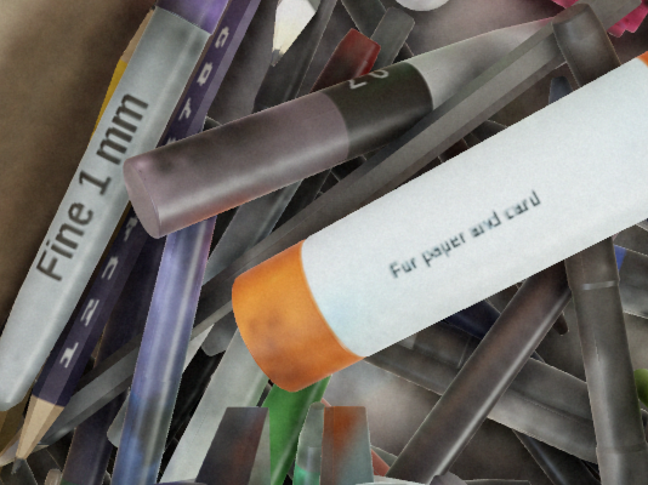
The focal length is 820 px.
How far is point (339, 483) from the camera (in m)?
0.103
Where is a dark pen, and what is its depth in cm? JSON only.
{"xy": [596, 261], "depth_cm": 14.5}
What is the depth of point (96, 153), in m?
0.154
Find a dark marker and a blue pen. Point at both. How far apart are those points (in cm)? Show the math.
Dark marker: at (336, 121), depth ≈ 14.4 cm
Blue pen: at (143, 410), depth ≈ 15.6 cm
Offset in the image plane ≈ 6.5 cm
Depth offset = 15.6 − 14.4 = 1.2 cm
Straight-line distance = √(offset in the image plane² + depth offset²) = √(6.5² + 1.2²) = 6.6 cm
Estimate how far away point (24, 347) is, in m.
0.156
